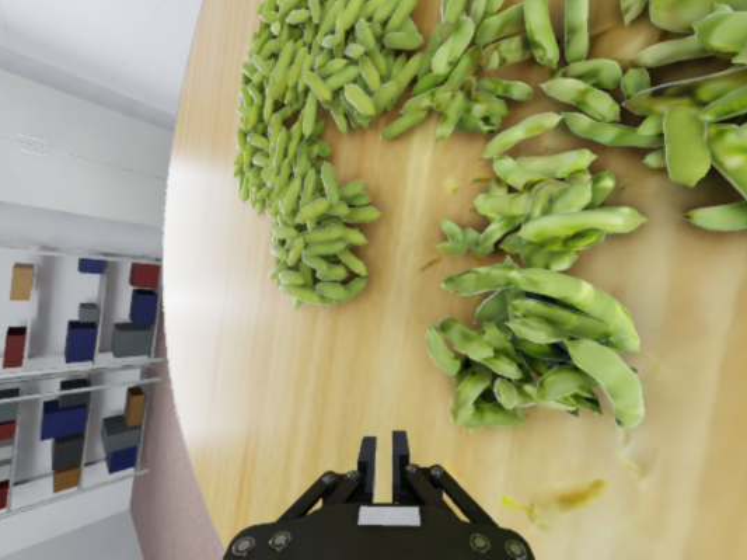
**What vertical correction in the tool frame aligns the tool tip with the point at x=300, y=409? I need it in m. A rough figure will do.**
The up/down offset of the point at x=300, y=409 from the tool axis, in the gripper frame, is 0.06 m down.

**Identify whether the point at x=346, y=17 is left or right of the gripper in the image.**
Aligning the TCP with the point at x=346, y=17 requires a shift to the left.

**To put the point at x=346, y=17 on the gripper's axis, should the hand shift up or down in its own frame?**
In the gripper's own frame, pointing straight at the point at x=346, y=17 requires the gripper to move up.

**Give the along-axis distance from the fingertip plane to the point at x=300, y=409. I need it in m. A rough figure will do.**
Moving straight along its axis, the tool tip reaches the level of the point at x=300, y=409 after 0.16 m.

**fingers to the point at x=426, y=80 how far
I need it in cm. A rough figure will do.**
The gap from the gripper tips to the point at x=426, y=80 is around 25 cm.

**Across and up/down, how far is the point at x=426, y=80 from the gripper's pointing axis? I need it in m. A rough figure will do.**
In the gripper frame, pointing the fingers straight at the point at x=426, y=80 calls for a shift of 0.03 m right and 0.23 m up.

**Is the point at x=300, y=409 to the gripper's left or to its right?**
To line up with the point at x=300, y=409, the gripper must shift left.

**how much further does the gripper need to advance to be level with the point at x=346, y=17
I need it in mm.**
In the gripper's forward direction, the gap from the tips to the point at x=346, y=17 measures 128 mm.

